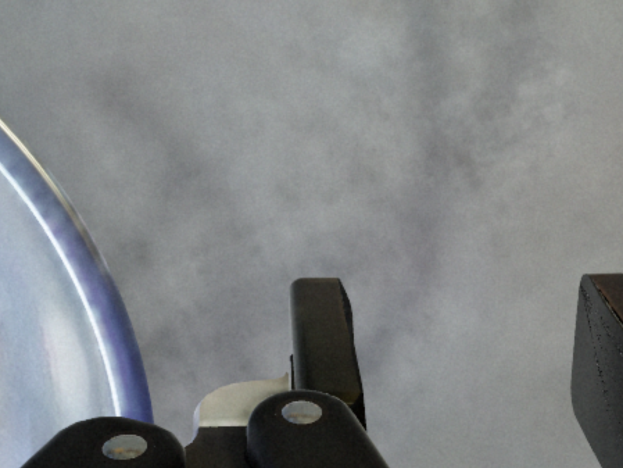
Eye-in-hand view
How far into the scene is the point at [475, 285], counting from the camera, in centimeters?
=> 29.6 centimeters
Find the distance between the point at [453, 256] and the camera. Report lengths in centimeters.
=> 29.4 centimeters
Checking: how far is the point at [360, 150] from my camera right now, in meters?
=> 0.286 meters
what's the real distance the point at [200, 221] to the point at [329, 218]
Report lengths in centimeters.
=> 3.1 centimeters
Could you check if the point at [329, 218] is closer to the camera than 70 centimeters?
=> yes
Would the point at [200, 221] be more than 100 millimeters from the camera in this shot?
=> yes
